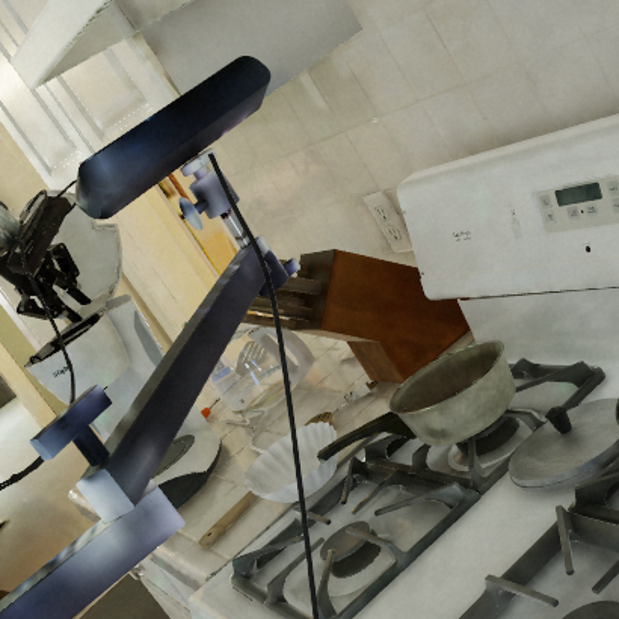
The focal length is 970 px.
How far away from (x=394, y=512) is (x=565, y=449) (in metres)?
0.282

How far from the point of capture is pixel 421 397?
48.89 inches

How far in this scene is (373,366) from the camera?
1.479m

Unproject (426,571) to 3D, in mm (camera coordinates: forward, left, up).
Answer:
(977, -119, -266)

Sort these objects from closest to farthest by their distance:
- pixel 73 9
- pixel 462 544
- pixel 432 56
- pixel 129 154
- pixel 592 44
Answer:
1. pixel 129 154
2. pixel 73 9
3. pixel 462 544
4. pixel 592 44
5. pixel 432 56

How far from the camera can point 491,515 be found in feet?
3.290

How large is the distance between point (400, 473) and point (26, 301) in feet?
2.246

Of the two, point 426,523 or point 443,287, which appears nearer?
point 426,523

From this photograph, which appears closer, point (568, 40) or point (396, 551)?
point (396, 551)

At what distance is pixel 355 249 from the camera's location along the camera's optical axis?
178.5 cm

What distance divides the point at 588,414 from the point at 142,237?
208.7 centimetres

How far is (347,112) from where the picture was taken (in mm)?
1523

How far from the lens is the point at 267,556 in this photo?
1204 mm

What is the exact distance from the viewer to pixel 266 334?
5.476 feet

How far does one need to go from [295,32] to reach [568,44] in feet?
1.280

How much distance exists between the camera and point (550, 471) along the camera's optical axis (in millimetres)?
973

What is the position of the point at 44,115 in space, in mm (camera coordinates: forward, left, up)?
(1656, 443, 325)

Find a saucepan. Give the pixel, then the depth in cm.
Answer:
[461, 385], 125.0 cm
